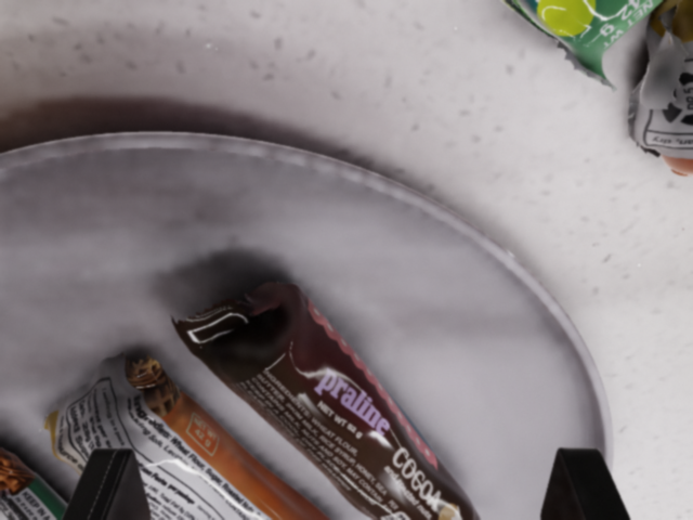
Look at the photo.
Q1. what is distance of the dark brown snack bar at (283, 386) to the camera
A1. 6 inches

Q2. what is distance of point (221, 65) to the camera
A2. 6 inches

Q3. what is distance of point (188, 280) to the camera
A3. 7 inches

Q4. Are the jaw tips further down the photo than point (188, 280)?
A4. yes

